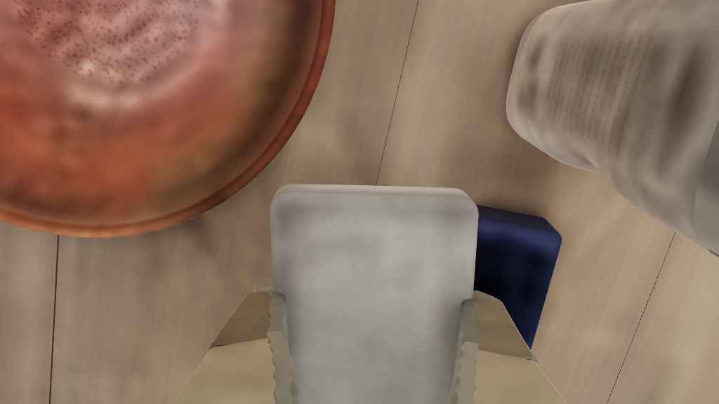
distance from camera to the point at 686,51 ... 5 in
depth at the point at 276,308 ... 6 in
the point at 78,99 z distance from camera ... 10 in
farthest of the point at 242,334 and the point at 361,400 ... the point at 361,400
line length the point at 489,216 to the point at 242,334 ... 6 in
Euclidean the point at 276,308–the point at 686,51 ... 5 in
